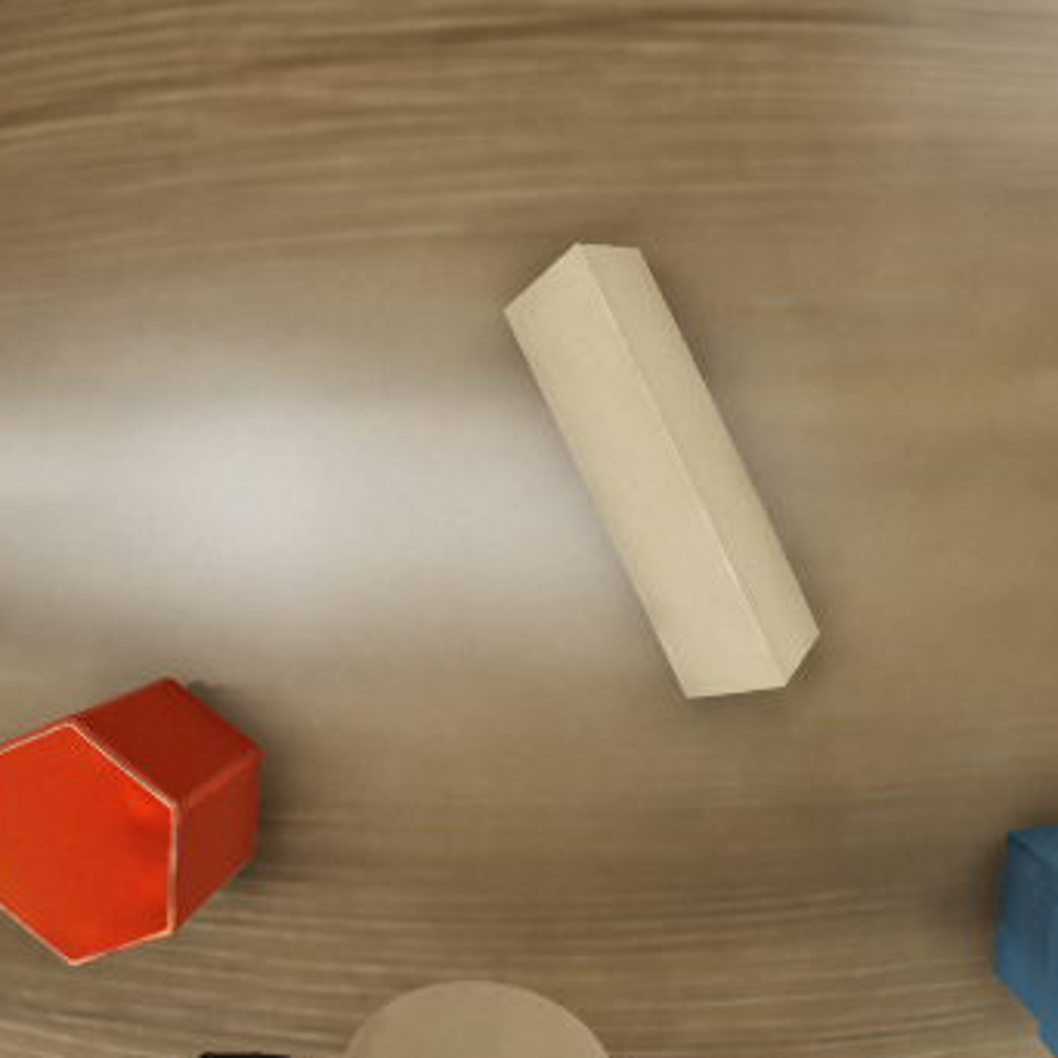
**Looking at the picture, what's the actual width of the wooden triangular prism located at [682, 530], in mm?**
Around 26 mm

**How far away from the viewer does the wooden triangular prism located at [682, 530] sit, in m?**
Around 0.164 m

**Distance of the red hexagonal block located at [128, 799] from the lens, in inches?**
Around 5.5 in

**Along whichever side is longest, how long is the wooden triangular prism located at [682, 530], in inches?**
Around 3.0 in

